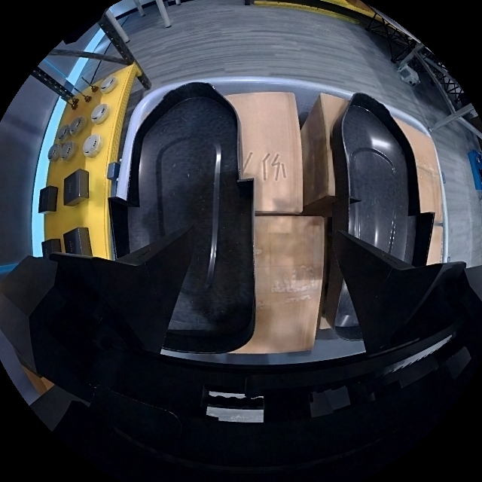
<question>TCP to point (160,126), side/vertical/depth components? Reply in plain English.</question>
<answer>Measured from the fingertips in the gripper frame, point (160,126) lies 12.5 cm left, 8.2 cm up and 13.9 cm forward.</answer>
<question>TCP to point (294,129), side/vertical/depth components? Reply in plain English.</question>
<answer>Measured from the fingertips in the gripper frame, point (294,129) lies 4.0 cm right, 7.1 cm up and 13.0 cm forward.</answer>
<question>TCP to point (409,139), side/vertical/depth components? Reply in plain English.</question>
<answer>Measured from the fingertips in the gripper frame, point (409,139) lies 25.0 cm right, 10.2 cm up and 15.2 cm forward.</answer>
